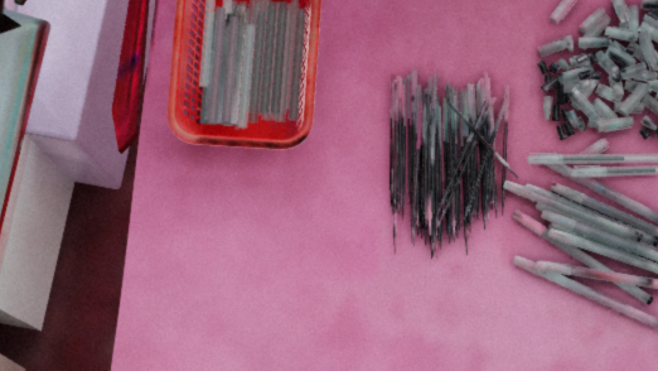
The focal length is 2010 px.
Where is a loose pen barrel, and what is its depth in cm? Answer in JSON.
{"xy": [296, 52], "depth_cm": 204.8}
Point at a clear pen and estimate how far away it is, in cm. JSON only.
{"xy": [619, 159], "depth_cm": 202.4}
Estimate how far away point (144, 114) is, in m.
2.066
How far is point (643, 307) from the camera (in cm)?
200.9
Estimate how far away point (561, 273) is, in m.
2.001
